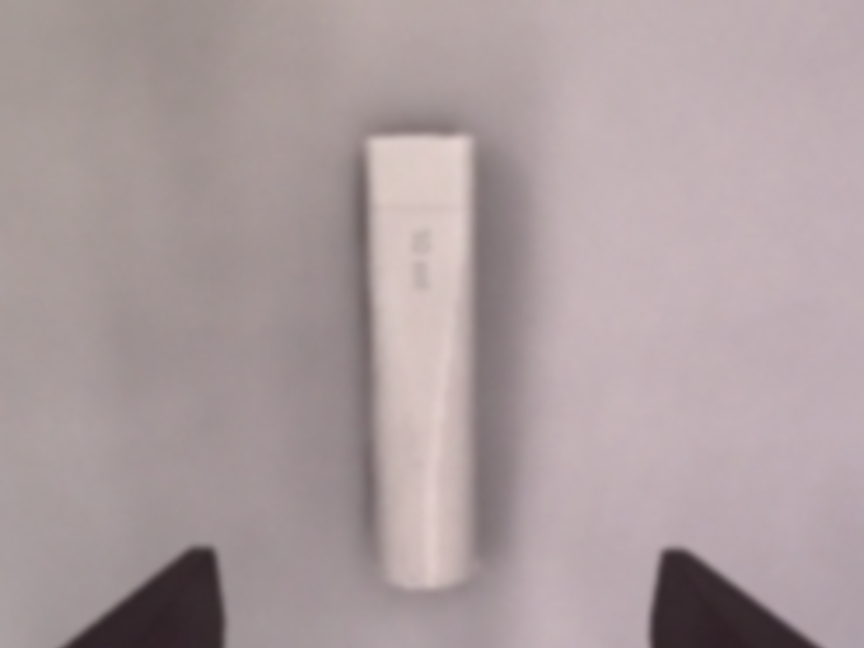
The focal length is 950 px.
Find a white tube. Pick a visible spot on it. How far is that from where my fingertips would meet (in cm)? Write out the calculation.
Where the fingertips would meet: pixel (437, 586), depth ≈ 11.9 cm
White tube: pixel (425, 183), depth ≈ 17.0 cm
Forward = object depth - fingertip depth = 17.0 - 11.9 = 5.1 cm
Right of the fingertips ≈ -0.2 cm
Down from the fingertips ≈ -6.2 cm
Distance = sqrt(forward^2 + right^2 + down^2) = sqrt(5.1^2 + (-0.2)^2 + (-6.2)^2) = 8.0 cm
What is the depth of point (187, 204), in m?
0.19
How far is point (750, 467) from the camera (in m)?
0.21
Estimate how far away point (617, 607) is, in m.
0.22
